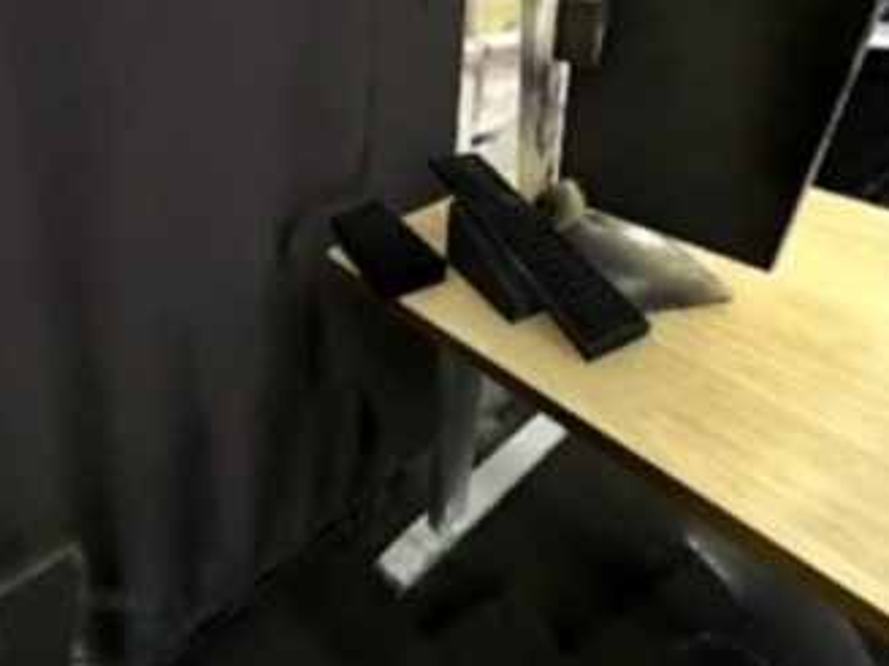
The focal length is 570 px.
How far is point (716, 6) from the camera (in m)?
0.54
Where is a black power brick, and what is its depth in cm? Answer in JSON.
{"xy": [402, 261], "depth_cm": 66.3}
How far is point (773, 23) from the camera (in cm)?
50.1
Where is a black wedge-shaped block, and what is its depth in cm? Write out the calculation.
Location: (481, 250)
Edges: (485, 299), (555, 227)
Size in pixels = sqrt((555 - 485)**2 + (299 - 227)**2) = 100 px
True size ~ 12.3 cm
Distance = focal length * true size / size in pixels = 570 * 12.3 / 100 = 70.1 cm
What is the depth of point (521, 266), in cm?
62.2
